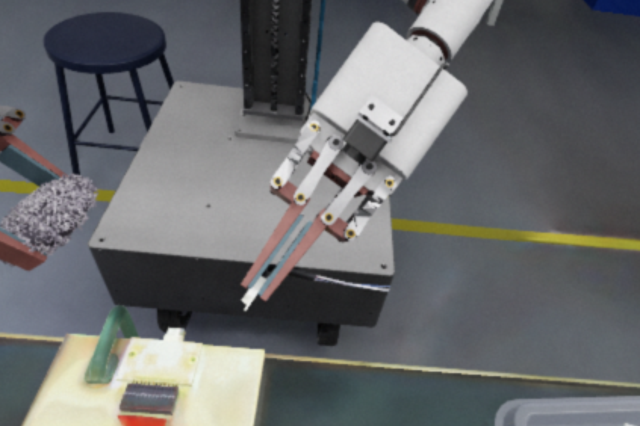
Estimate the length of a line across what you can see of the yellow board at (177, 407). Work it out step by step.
Physical size ≈ 13.9 cm
Edge pixels: (36, 396), (255, 414)
Apparent size = sqrt((255 - 36)^2 + (414 - 396)^2) = 220 px
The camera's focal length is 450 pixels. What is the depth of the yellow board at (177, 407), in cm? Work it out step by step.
Distance from the camera = focal length * physical size / apparent size = 450 * 13.9 / 220 = 28.4 cm
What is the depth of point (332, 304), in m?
0.908
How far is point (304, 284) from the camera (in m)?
0.860
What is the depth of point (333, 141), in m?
0.305
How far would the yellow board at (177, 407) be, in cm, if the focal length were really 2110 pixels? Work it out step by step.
Distance from the camera = focal length * physical size / apparent size = 2110 * 13.9 / 220 = 133.3 cm
